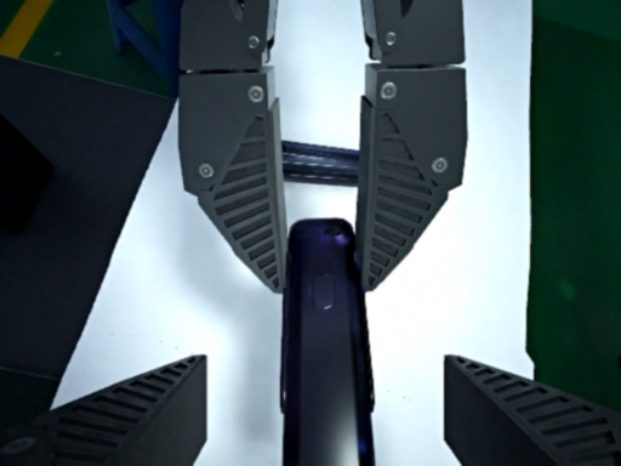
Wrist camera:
Question: What's the camera depth reading for the spot at 539,270?
Answer: 0.333 m

Question: Is the spot at 351,364 in front of the spot at 214,51, as seen from the camera? (yes/no)
Answer: No

Question: Tell me how far into the scene the spot at 535,390 sits, measured from the camera.
Answer: 0.093 m

